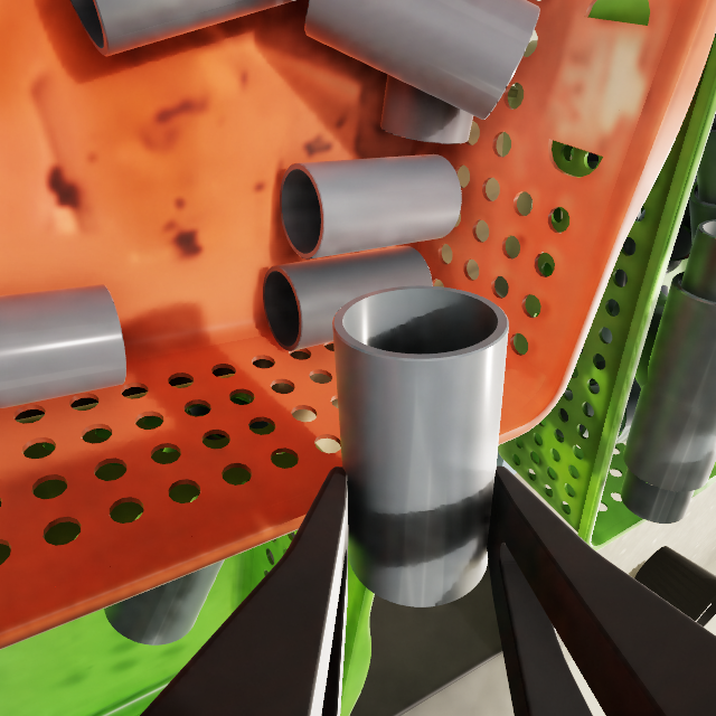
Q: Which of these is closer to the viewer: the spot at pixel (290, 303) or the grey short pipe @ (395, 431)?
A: grey short pipe @ (395, 431)
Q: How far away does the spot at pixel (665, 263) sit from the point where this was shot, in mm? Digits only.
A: 234
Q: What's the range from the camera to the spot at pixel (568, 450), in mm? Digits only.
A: 323
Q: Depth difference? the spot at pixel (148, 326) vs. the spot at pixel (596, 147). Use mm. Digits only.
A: 32
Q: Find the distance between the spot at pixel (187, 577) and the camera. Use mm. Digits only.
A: 218
